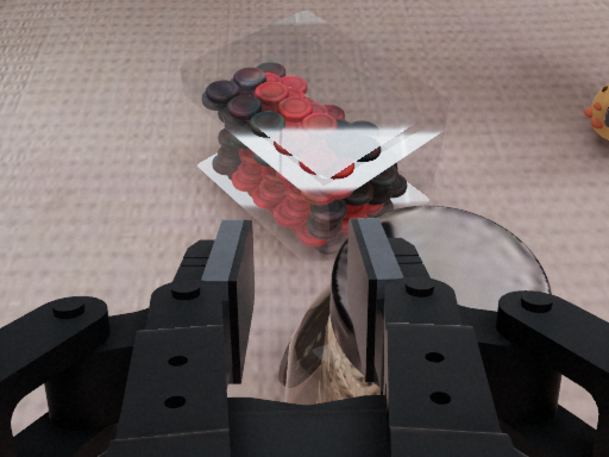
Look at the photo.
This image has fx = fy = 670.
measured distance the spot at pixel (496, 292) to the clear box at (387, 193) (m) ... 0.121
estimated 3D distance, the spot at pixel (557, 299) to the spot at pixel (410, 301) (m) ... 0.025
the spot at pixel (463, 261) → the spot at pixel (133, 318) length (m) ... 0.125
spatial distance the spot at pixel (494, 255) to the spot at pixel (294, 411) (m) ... 0.143
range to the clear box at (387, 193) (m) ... 0.319
